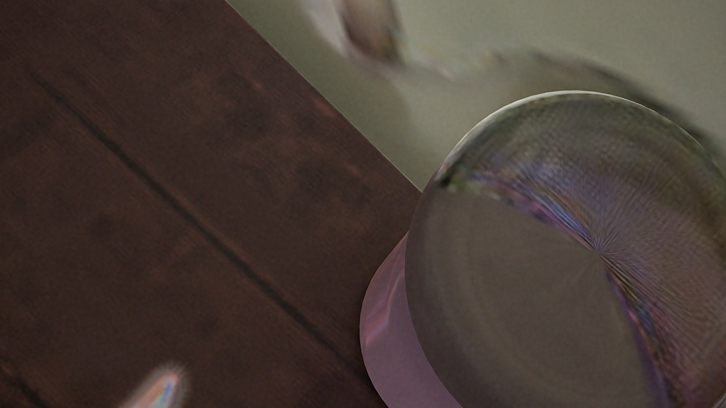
Q: Tell me the distance from the camera to the point at (426, 323). Reply in plain English.
A: Estimated at 0.161 m.
Q: Tell me the distance from the camera to the point at (639, 344). Reply in plain English.
A: Estimated at 0.161 m.
Q: Tell me the distance from the camera to the point at (651, 285). Reply in plain English.
A: Estimated at 0.165 m.
Q: Tell me the distance from the camera to the point at (641, 117). Reply in plain English.
A: Estimated at 0.176 m.
